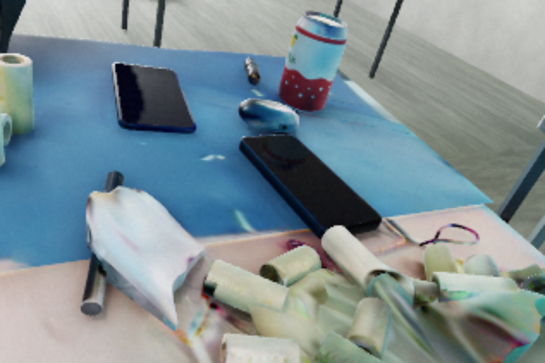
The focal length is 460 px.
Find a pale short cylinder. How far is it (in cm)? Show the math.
Position in the image: (251, 291)
Opposite edges: (208, 275), (282, 306)
Apparent span = sqrt((282 - 208)^2 + (306 - 275)^2) = 80 px
True span: about 5.0 cm
Depth = focal length * true span / apparent span = 460 * 5.0 / 80 = 28.8 cm
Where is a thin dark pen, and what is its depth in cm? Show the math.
Position in the image: (97, 296)
Opposite edges: (90, 316), (98, 259)
Apparent span = sqrt((98 - 90)^2 + (316 - 259)^2) = 58 px
True span: about 3.5 cm
Depth = focal length * true span / apparent span = 460 * 3.5 / 58 = 27.8 cm
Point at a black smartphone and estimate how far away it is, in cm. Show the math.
Position in the image: (148, 88)
Opposite edges: (115, 95), (187, 100)
Apparent span = sqrt((187 - 115)^2 + (100 - 95)^2) = 72 px
True span: about 7.6 cm
Depth = focal length * true span / apparent span = 460 * 7.6 / 72 = 48.6 cm
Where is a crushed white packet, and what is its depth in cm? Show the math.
Position in the image: (134, 233)
Opposite edges: (86, 206), (183, 279)
Apparent span = sqrt((183 - 86)^2 + (279 - 206)^2) = 121 px
True span: about 8.0 cm
Depth = focal length * true span / apparent span = 460 * 8.0 / 121 = 30.4 cm
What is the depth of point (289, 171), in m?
0.433
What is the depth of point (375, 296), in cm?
30.6
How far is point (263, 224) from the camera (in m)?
0.375
